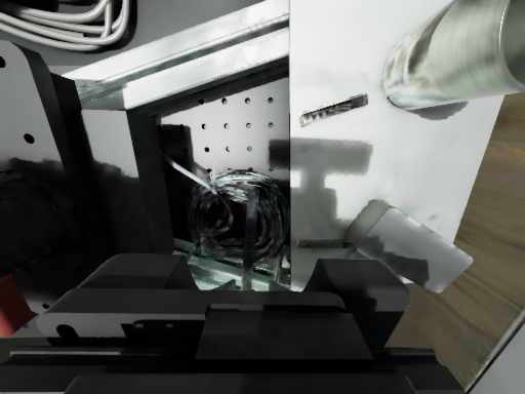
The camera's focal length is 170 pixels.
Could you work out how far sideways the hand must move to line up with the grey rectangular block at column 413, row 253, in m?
right: 0.159 m
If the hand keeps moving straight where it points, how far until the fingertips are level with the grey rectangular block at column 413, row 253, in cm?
2.3 cm
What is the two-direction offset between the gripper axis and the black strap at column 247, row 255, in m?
left: 0.008 m, down: 0.019 m
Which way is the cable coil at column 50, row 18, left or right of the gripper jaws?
left
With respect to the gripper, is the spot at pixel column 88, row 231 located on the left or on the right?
left
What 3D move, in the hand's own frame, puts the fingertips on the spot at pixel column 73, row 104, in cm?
left: 12.5 cm, up: 14.1 cm, forward: 3.4 cm
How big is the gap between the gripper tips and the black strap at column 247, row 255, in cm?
5.8 cm
